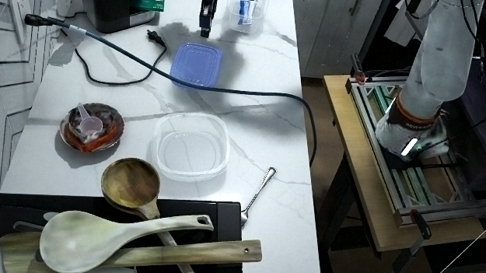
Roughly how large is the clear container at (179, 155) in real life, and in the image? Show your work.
True size ≈ 17.0 cm
Edges: (151, 147), (230, 147)
Size in pixels = 230 - 151 = 79 px
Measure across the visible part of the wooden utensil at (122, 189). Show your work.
True size ≈ 7.2 cm
Edges: (101, 189), (159, 189)
Size in pixels = 159 - 101 = 58 px
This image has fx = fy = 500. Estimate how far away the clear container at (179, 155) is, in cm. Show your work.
Depth = focal length × true size / size in pixels = 500 × 17.0 / 79 = 107.6 cm
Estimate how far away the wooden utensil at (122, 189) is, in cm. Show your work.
Depth = focal length × true size / size in pixels = 500 × 7.2 / 58 = 62.1 cm
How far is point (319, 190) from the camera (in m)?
2.217
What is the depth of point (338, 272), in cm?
197.9
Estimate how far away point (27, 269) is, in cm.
56.2
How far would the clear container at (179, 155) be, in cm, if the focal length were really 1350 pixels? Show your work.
Depth = focal length × true size / size in pixels = 1350 × 17.0 / 79 = 290.5 cm
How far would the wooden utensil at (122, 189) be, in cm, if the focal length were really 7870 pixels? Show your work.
Depth = focal length × true size / size in pixels = 7870 × 7.2 / 58 = 977.0 cm
